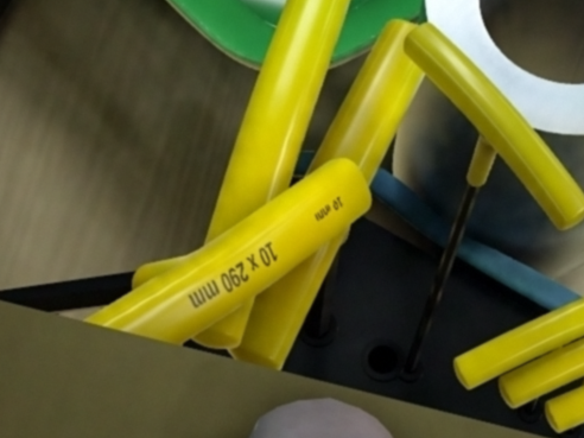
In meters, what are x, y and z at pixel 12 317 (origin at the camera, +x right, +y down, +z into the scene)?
(-0.067, 0.023, 0.485)

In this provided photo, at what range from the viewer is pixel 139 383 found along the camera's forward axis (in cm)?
48.0

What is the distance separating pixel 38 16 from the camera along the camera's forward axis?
2.862 feet

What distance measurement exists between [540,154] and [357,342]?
200mm

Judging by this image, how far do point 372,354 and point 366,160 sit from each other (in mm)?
155

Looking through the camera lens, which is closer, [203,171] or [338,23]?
[338,23]

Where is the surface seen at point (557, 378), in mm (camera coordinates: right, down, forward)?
(91, 55, 695)

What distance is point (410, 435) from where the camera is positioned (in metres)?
0.477

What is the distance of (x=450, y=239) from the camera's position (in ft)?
2.239

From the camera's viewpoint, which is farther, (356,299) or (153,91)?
(153,91)

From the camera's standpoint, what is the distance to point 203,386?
1.574ft

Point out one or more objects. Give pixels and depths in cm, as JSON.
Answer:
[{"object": "hex key", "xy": [495, 127], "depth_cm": 60.5}]

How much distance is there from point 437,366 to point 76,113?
19.2cm

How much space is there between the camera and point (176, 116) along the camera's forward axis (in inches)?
33.74

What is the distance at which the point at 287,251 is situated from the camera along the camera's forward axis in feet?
1.947

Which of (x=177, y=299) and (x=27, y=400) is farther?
(x=177, y=299)

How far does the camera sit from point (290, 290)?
630 millimetres

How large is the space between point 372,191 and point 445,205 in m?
0.031
